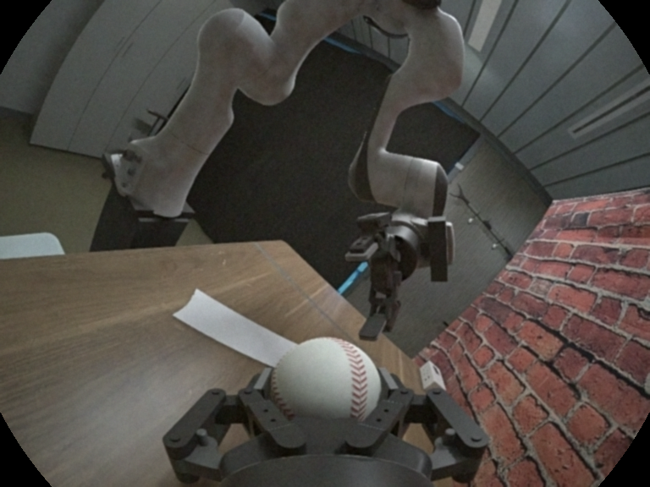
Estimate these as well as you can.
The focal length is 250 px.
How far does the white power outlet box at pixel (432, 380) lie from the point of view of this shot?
63 centimeters
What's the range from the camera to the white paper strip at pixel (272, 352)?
36 centimeters
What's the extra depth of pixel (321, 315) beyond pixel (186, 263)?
22 centimeters
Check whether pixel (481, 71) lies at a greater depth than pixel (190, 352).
yes
